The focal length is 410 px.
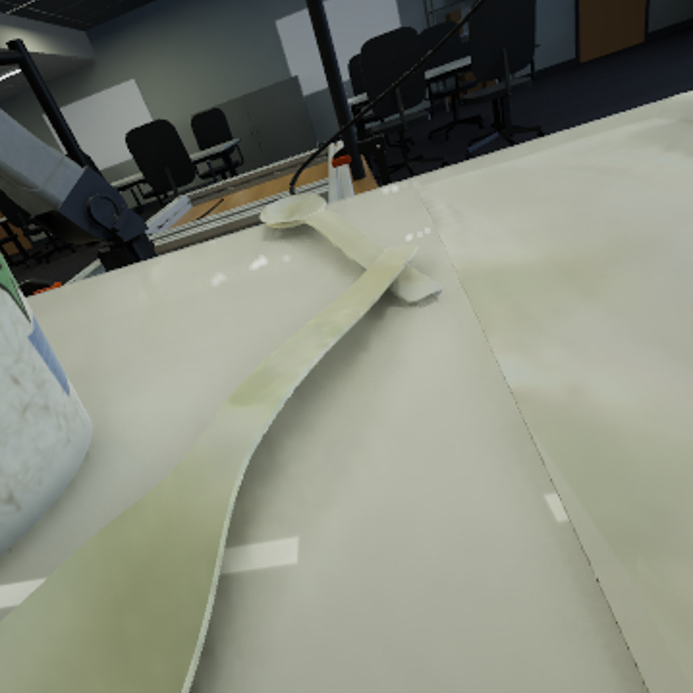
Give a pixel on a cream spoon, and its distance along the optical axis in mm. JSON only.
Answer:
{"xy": [56, 680], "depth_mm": 55}

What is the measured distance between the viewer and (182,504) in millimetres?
65

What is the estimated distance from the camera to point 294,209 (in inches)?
8.69

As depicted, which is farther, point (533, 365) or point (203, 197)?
point (203, 197)

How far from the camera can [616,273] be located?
0.097 meters

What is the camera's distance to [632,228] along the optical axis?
0.361 ft

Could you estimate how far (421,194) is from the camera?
7.33 inches

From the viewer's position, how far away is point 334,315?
9.8cm

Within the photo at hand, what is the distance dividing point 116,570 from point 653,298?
0.107 meters

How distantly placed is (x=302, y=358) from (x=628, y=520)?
0.177ft

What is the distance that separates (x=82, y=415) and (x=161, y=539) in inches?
2.11

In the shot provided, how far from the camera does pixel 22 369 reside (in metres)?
0.078

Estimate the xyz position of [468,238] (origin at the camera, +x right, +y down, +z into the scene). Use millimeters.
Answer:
(38, -35, 131)

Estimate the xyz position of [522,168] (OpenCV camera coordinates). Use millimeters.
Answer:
(74, -78, 177)

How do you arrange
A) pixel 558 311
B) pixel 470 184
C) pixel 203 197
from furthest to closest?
1. pixel 203 197
2. pixel 470 184
3. pixel 558 311

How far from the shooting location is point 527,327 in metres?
0.088

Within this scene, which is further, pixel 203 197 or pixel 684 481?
pixel 203 197

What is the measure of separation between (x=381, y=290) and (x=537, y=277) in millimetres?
38
